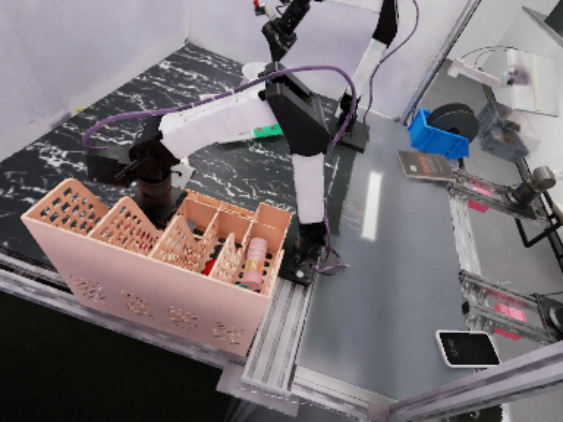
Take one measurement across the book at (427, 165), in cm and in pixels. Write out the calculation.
Actual span ≈ 20.3 cm
Opposite edges: (400, 163), (451, 168)
Span in the image = sqrt((451 - 400)^2 + (168 - 163)^2) = 51 px
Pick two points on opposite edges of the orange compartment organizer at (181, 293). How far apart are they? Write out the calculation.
Actual span ≈ 45.2 cm
Opposite edges: (29, 208), (274, 286)
Span in the image = sqrt((274 - 29)^2 + (286 - 208)^2) = 257 px
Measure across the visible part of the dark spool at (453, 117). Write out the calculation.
Actual span ≈ 18.8 cm
Opposite edges: (434, 109), (479, 128)
Span in the image = sqrt((479 - 434)^2 + (128 - 109)^2) = 49 px
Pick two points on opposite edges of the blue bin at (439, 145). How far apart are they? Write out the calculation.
Actual span ≈ 28.2 cm
Opposite edges: (411, 123), (469, 157)
Span in the image = sqrt((469 - 411)^2 + (157 - 123)^2) = 67 px
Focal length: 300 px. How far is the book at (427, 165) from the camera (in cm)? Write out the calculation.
Distance = focal length * actual span / span in the image = 300 * 20.3 / 51 = 119.4 cm
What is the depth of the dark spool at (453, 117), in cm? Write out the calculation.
Distance = focal length * actual span / span in the image = 300 * 18.8 / 49 = 115.1 cm
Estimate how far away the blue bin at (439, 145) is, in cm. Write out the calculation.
Distance = focal length * actual span / span in the image = 300 * 28.2 / 67 = 126.3 cm
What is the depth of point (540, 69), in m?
1.153
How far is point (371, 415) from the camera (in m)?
0.582
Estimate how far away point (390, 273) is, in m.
0.823
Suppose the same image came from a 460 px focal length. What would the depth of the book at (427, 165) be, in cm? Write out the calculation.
Distance = focal length * actual span / span in the image = 460 * 20.3 / 51 = 183.1 cm
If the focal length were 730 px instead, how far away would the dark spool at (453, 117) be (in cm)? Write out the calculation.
Distance = focal length * actual span / span in the image = 730 * 18.8 / 49 = 280.1 cm
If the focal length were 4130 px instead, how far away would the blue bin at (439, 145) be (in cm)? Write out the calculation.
Distance = focal length * actual span / span in the image = 4130 * 28.2 / 67 = 1738.3 cm
